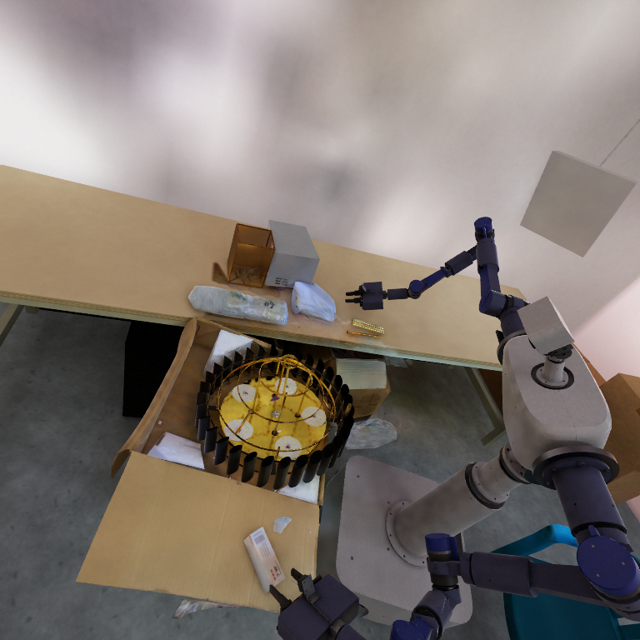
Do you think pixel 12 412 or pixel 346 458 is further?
pixel 346 458

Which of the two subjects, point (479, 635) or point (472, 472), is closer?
point (472, 472)

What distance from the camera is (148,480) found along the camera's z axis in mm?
896

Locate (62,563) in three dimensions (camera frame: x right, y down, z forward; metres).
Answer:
(-0.941, 0.892, 1.369)

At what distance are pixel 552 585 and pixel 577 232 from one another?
1.88 meters

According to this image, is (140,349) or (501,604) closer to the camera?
(140,349)

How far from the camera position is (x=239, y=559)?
87.4 centimetres

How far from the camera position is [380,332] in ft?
5.36

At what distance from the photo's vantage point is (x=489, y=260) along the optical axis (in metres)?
1.36

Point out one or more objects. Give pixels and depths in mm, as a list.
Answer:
- white pouch (315, 296): 1578 mm
- grey carton (296, 256): 1502 mm
- transparent amber container (243, 267): 1481 mm
- white block (177, 448): 1041 mm
- white small product box (262, 557): 867 mm

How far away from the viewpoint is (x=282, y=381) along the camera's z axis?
136.0 centimetres

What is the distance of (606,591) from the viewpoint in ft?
2.07

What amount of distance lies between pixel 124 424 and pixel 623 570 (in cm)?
185.9

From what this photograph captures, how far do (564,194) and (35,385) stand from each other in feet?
9.34

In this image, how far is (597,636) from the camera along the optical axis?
4.686ft

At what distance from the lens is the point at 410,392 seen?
103.63 inches

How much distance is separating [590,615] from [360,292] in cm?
157.2

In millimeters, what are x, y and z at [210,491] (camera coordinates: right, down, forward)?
(-276, 432, 943)
